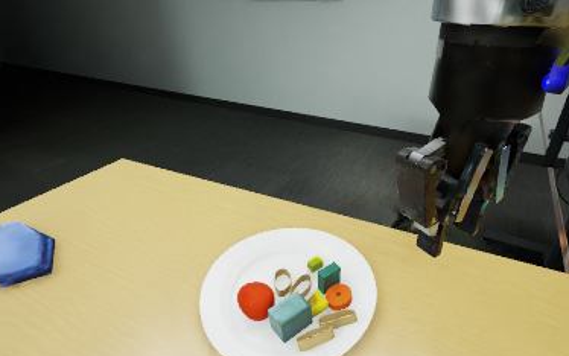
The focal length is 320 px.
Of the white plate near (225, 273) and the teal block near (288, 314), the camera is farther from the white plate.
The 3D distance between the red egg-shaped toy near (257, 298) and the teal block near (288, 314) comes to 4 centimetres.
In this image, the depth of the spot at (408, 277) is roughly 43 centimetres.
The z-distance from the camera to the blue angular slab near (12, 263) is 50 centimetres.
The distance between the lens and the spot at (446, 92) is 20 centimetres.
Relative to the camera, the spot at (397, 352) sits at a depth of 34 centimetres.
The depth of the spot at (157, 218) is 60 centimetres.
